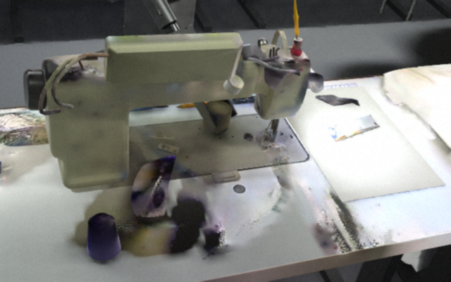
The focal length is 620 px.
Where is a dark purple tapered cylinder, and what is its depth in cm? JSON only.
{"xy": [106, 242], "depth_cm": 105.5}
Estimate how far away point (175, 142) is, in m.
1.351
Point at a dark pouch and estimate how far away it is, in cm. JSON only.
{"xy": [147, 193], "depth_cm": 119.4}
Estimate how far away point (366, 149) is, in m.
1.416
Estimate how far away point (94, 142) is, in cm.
116.2
